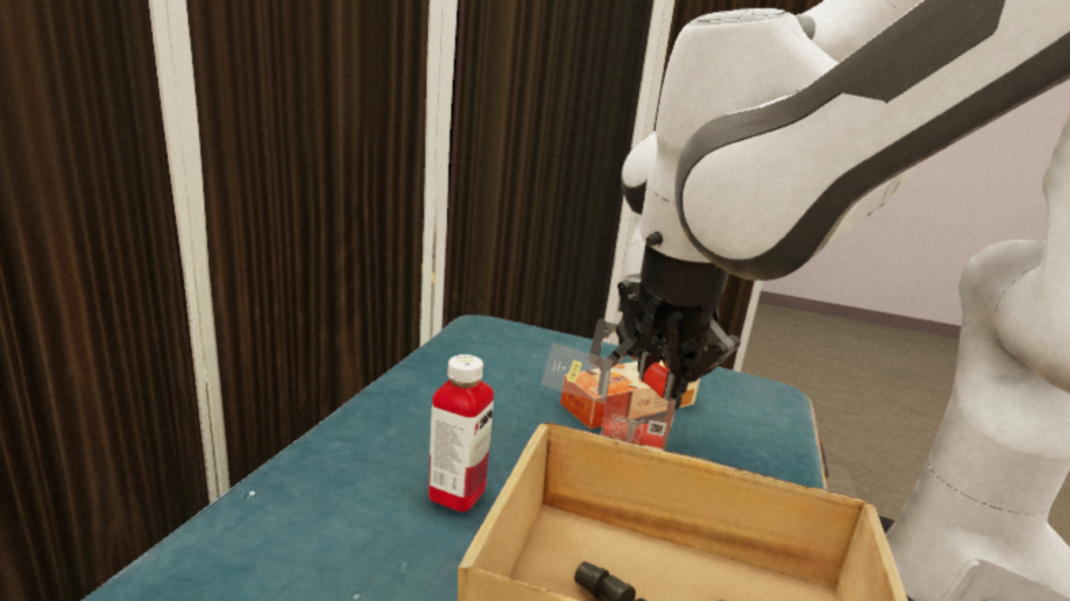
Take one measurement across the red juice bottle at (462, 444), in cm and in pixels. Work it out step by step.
Actual size ≈ 7.1 cm
Edge pixels: (430, 443), (489, 446)
Size in pixels = √((489 - 430)² + (446 - 443)²) = 59 px
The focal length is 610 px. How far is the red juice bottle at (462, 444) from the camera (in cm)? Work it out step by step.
Depth = focal length × actual size / size in pixels = 610 × 7.1 / 59 = 73.4 cm
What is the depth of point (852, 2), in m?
0.58
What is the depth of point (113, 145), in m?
0.87
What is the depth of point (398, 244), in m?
1.38
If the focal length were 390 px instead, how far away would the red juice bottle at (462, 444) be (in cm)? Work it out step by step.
Depth = focal length × actual size / size in pixels = 390 × 7.1 / 59 = 46.9 cm
